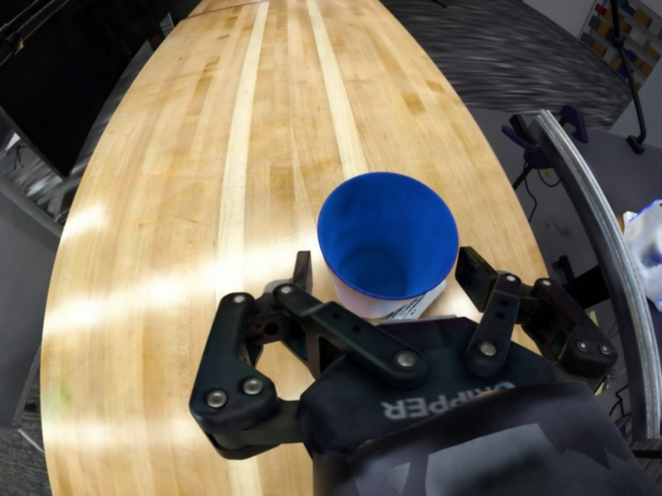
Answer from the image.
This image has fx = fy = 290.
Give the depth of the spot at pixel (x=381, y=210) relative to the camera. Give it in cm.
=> 20.5cm.
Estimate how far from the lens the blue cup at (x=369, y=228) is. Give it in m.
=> 0.224m.
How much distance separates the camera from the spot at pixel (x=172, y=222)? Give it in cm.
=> 27.2cm.
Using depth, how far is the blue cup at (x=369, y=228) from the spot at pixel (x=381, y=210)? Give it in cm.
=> 2.3cm.
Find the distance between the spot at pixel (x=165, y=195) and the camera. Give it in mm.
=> 288mm.
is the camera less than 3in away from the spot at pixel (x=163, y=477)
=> No.
